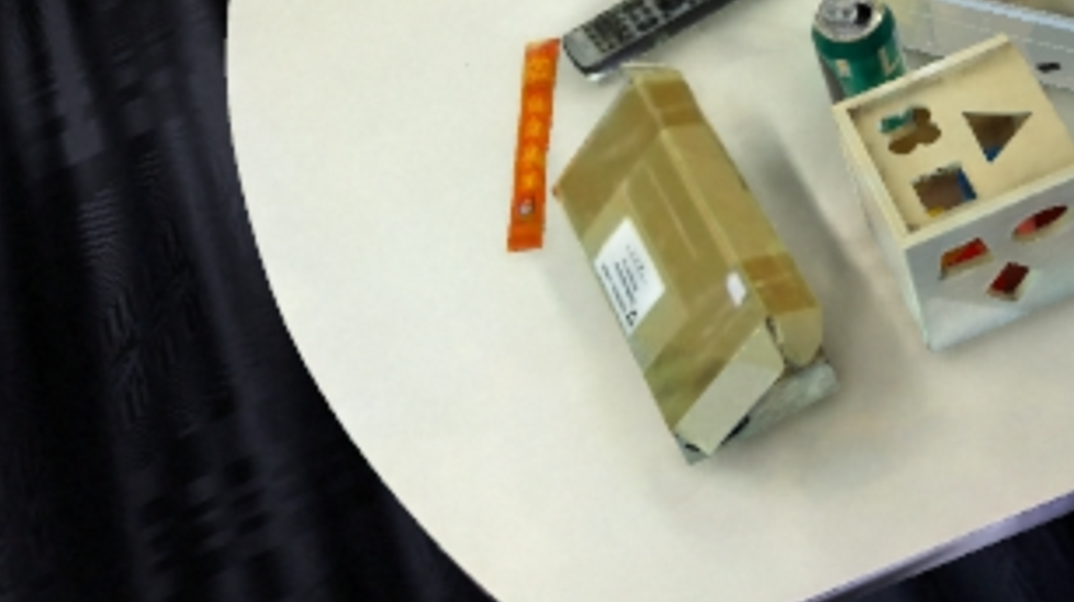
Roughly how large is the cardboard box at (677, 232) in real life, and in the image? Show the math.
True size: about 27.5 cm
Edges: (612, 102), (772, 423)
Size in the image = sqrt((772 - 612)^2 + (423 - 102)^2) = 359 px
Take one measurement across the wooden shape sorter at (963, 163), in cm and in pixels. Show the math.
True size: about 19.5 cm
Edges: (922, 66), (1028, 312)
Size in the image = sqrt((1028 - 922)^2 + (312 - 66)^2) = 268 px
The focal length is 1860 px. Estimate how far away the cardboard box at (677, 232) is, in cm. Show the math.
Depth = focal length * true size / size in the image = 1860 * 27.5 / 359 = 142.5 cm
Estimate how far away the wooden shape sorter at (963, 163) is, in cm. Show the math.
Depth = focal length * true size / size in the image = 1860 * 19.5 / 268 = 135.3 cm
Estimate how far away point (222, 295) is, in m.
2.526
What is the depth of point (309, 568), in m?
2.247
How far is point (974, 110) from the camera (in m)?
1.311
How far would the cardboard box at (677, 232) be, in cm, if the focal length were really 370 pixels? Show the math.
Depth = focal length * true size / size in the image = 370 * 27.5 / 359 = 28.3 cm
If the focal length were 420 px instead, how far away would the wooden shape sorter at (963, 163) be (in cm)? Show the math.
Depth = focal length * true size / size in the image = 420 * 19.5 / 268 = 30.6 cm
